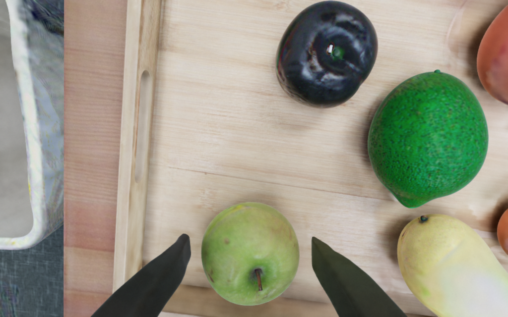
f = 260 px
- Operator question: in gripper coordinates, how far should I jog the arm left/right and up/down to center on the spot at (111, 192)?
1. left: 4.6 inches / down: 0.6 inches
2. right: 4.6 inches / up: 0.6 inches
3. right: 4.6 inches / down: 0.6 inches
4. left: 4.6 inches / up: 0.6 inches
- 4
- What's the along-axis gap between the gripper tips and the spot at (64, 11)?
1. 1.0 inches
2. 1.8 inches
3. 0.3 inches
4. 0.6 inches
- 2
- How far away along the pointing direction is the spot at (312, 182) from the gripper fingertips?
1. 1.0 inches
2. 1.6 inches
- 2
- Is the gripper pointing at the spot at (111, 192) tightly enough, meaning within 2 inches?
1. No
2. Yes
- 1
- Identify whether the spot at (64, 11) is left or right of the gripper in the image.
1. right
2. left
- 2
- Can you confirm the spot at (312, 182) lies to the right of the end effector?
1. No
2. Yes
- 2
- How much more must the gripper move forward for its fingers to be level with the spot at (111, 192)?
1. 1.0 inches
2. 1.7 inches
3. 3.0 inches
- 2
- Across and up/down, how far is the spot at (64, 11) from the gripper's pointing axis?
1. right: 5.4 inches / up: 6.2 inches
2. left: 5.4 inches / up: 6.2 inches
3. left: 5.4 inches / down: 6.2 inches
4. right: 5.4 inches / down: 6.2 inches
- 2
